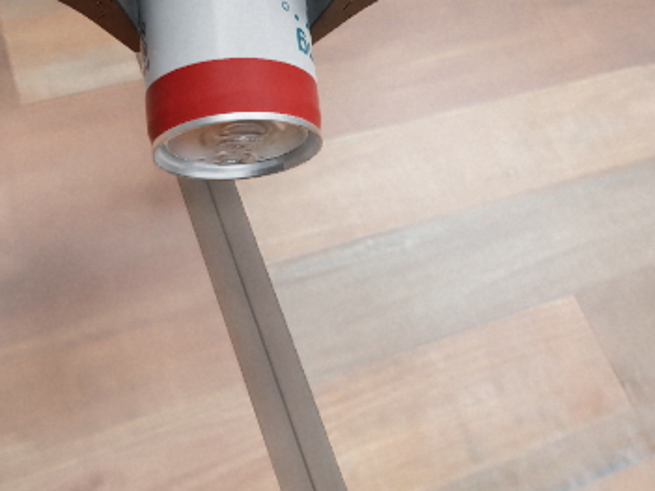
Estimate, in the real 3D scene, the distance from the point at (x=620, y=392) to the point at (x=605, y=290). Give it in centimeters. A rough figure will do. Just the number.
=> 5
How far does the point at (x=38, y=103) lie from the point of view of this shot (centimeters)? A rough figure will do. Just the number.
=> 37
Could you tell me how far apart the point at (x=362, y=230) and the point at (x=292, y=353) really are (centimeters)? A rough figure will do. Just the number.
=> 6
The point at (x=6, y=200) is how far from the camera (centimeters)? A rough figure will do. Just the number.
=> 35
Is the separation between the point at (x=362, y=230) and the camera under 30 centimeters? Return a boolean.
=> false
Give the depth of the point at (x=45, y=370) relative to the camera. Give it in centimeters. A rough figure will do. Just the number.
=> 32
